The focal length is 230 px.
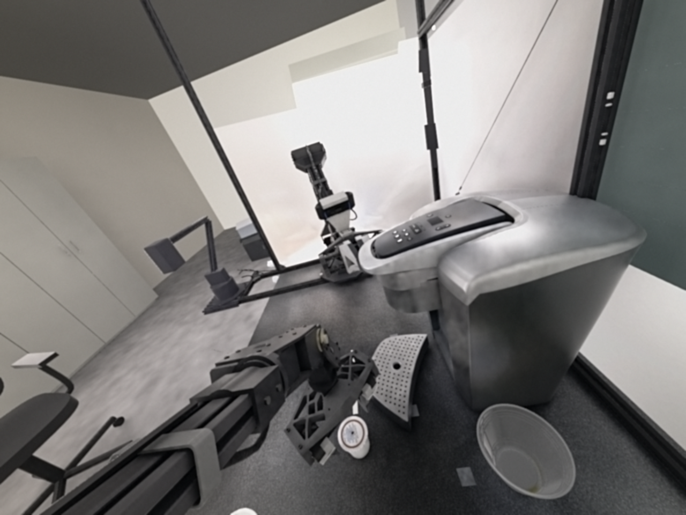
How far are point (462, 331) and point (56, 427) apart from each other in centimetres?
182.2

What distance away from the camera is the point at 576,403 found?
36.4cm

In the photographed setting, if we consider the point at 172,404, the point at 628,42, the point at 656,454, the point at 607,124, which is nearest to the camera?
the point at 628,42

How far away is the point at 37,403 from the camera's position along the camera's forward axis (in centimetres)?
119.4

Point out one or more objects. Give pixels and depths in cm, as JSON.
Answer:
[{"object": "translucent plastic cup", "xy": [508, 444], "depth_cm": 34.4}, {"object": "white coffee capsule", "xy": [350, 441], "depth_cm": 37.1}]

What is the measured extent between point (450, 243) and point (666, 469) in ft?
1.27

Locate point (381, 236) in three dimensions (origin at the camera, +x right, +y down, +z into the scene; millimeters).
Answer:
(64, -35, 374)

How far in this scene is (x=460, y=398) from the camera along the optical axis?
0.42 m

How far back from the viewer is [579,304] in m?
0.26

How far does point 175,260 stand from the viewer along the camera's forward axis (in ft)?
2.43

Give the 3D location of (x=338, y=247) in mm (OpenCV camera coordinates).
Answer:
(-9, -21, 454)

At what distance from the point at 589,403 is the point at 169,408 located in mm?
2085

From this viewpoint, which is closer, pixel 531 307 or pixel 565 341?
pixel 531 307

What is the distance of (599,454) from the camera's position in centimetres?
31.2

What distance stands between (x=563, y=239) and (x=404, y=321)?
1.380ft

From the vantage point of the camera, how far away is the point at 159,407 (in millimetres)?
1543

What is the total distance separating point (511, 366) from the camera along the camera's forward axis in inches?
12.52

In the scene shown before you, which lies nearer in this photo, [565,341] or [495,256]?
[495,256]
